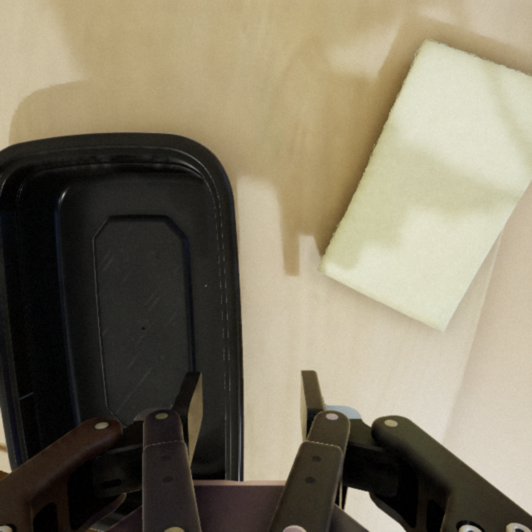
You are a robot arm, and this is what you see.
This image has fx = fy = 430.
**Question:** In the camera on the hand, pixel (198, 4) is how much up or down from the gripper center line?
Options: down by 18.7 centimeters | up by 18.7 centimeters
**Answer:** up by 18.7 centimeters

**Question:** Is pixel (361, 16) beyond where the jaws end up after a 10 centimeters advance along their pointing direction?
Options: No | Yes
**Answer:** No

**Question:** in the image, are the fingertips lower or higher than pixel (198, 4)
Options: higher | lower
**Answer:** lower

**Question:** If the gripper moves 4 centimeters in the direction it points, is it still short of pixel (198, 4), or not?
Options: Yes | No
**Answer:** Yes

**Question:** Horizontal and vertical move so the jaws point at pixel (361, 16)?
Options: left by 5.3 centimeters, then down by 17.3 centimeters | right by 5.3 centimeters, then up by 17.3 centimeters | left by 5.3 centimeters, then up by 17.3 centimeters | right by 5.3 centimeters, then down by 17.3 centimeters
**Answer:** right by 5.3 centimeters, then up by 17.3 centimeters

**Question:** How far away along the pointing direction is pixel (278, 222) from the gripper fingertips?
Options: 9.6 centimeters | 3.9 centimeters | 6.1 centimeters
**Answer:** 6.1 centimeters

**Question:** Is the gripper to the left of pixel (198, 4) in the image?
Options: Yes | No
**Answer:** No

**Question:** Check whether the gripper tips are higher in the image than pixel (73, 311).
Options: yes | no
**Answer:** no

